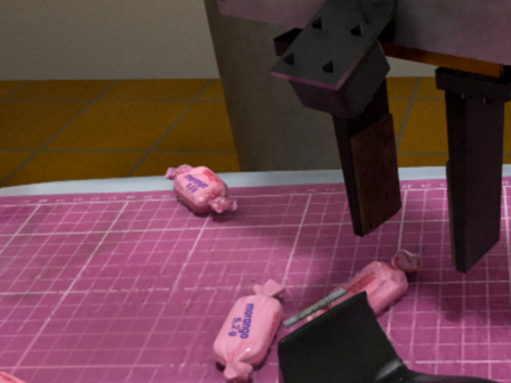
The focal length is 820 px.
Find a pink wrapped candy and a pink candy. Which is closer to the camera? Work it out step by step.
Pink wrapped candy: at (236, 335), depth ~ 31.9 cm
Pink candy: at (205, 197), depth ~ 41.9 cm
Depths: 31.9 < 41.9
Closer: pink wrapped candy
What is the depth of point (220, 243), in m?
0.40
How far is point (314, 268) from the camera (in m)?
0.38
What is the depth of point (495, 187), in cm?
30.5
